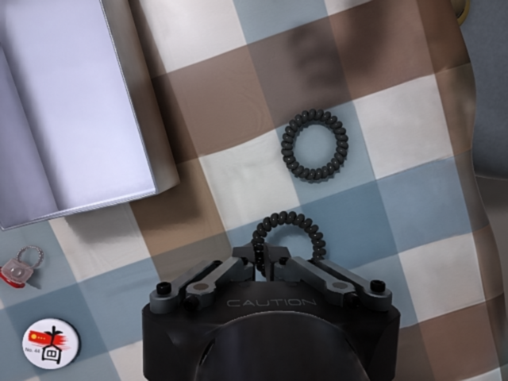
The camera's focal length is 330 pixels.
### In gripper coordinates, how is the white pin badge offset from the fingertips, in meters?
Relative to the jaws and in their own frame, the white pin badge is 0.175 metres left, 0.092 metres down and 0.029 metres forward.

